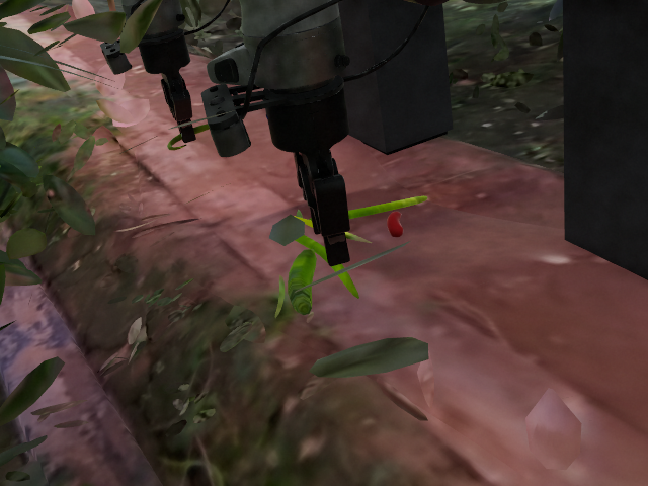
depth reading for the fallen leaf near 564,434 ... 59.3 cm
the long green pepper near 360,212 or the surface at 240,115 farther away ... the long green pepper near 360,212
camera range to the surface at 158,1 ... 53.9 cm
nearest pick (the surface at 374,101, the surface at 624,197) ... the surface at 624,197
sensor-to-surface at 584,149 distance ... 77.2 cm
